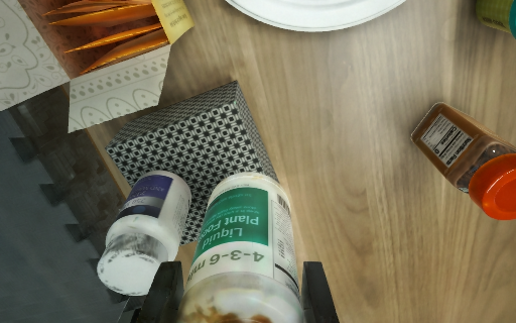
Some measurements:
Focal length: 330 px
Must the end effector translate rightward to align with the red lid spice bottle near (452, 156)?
yep

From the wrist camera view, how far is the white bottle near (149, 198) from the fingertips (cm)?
12.0

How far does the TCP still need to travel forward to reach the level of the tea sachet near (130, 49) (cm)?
11.4

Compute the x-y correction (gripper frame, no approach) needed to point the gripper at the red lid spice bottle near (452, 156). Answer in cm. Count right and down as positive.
(15.3, 1.3)

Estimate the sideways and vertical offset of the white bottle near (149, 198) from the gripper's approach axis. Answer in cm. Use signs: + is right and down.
(-6.8, 2.6)

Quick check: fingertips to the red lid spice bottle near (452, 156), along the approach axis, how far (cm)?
13.1

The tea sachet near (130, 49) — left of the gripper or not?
yep

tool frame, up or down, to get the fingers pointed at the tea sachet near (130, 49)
up

